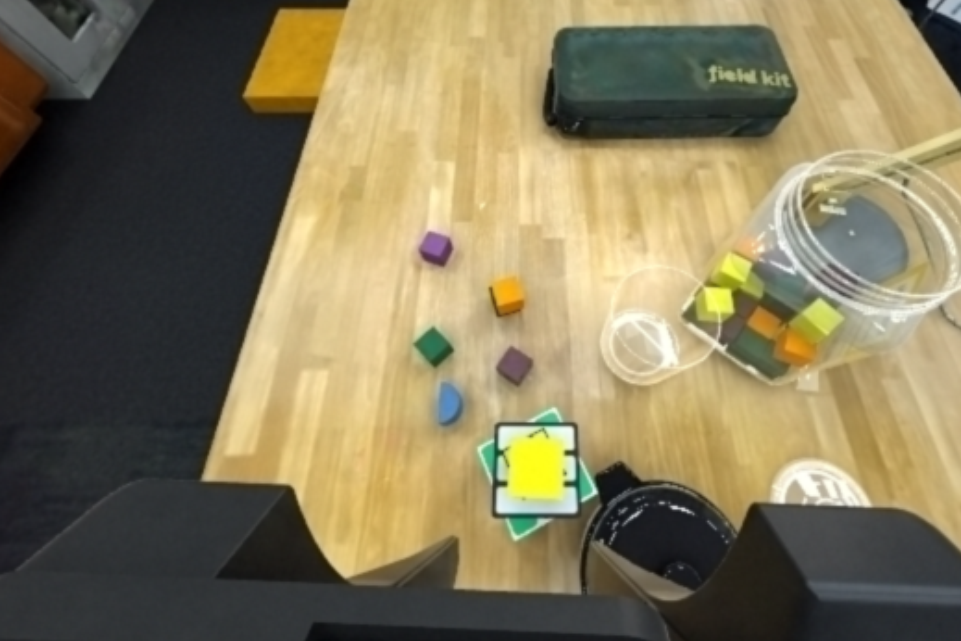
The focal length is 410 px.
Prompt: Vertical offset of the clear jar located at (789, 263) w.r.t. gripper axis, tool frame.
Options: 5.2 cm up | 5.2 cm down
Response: 5.2 cm up

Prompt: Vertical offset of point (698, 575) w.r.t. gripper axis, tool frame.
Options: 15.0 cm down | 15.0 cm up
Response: 15.0 cm down

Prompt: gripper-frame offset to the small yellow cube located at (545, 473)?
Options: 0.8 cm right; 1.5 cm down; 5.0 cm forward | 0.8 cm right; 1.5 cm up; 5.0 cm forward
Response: 0.8 cm right; 1.5 cm down; 5.0 cm forward

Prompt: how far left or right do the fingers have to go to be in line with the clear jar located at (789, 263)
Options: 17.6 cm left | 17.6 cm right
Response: 17.6 cm right

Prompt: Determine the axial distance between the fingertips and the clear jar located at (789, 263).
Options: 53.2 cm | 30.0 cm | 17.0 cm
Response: 17.0 cm

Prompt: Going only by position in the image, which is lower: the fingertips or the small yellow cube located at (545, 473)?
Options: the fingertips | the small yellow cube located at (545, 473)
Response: the fingertips

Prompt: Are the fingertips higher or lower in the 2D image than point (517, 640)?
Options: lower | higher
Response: higher

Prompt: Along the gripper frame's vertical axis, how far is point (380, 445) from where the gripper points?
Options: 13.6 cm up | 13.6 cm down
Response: 13.6 cm down

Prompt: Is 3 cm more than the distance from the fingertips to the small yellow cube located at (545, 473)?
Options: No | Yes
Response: No

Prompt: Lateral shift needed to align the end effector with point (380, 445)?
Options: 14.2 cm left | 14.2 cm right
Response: 14.2 cm left

